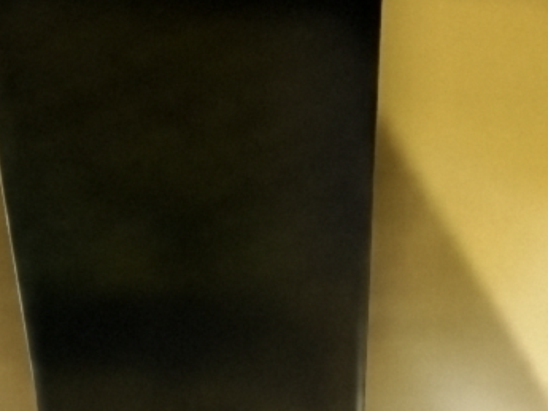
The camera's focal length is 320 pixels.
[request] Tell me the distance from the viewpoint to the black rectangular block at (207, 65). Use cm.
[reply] approximately 4.6 cm
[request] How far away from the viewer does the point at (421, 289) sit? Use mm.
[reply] approximately 88 mm
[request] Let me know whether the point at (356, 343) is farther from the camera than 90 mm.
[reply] no
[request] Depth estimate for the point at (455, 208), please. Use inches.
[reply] approximately 3.2 in
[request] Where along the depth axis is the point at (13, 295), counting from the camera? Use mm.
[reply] approximately 79 mm
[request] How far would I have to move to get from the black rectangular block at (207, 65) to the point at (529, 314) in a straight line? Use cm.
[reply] approximately 10.7 cm
